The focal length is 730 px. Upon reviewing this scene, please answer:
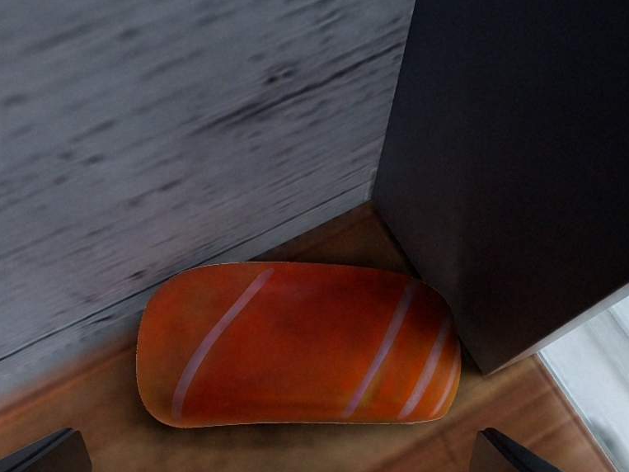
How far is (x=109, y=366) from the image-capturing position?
15.5 centimetres

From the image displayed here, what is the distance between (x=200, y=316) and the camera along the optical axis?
0.134m

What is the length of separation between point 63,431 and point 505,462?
68 millimetres

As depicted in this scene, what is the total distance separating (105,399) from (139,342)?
0.066 feet

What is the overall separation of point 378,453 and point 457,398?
2.0 centimetres

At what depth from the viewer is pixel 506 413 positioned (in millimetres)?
153

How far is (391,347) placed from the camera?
0.432 feet

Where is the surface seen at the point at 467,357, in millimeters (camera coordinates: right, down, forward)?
(33, 26, 157)

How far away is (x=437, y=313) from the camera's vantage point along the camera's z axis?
0.468 ft

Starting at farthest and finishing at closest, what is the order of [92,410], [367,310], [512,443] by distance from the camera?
[92,410], [367,310], [512,443]

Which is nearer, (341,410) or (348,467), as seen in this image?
(341,410)

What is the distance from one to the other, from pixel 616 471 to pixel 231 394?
0.267 ft

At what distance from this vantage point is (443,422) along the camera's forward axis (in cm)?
15.3

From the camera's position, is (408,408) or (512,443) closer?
(512,443)

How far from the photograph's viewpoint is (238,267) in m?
0.137

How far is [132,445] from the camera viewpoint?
0.493 ft

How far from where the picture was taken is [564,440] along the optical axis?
0.152 m

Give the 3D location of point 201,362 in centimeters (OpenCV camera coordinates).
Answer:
(-2.0, 2.3, 13.1)

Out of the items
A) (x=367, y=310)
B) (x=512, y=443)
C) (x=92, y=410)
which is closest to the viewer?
(x=512, y=443)

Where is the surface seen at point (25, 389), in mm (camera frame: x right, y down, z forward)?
(-61, 32, 154)
